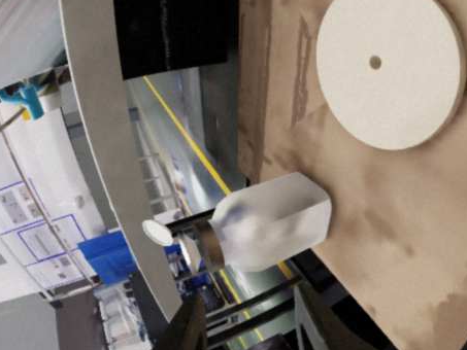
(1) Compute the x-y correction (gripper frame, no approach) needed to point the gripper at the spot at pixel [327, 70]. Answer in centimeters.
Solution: 5.8 cm right; 7.9 cm up
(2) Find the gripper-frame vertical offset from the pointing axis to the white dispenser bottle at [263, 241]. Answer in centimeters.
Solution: 3.5 cm down
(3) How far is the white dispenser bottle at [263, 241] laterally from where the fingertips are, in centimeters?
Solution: 1.6 cm right
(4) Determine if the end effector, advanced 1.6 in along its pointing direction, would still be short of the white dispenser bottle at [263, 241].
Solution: Yep
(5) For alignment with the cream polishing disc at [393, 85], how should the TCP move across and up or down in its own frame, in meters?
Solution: 0.080 m right; 0.077 m up
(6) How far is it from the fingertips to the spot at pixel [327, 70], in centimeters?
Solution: Around 14.4 cm
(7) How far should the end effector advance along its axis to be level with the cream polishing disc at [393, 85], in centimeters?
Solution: Around 5.8 cm
